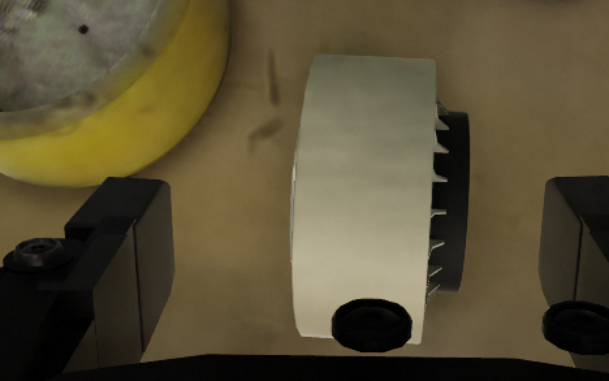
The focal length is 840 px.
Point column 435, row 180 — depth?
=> 0.176 m or so.
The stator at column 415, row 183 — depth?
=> 0.166 m or so.
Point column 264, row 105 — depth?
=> 0.244 m or so.
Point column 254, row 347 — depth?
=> 0.229 m or so.
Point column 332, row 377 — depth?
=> 0.064 m or so.
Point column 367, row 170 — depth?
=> 0.167 m or so.
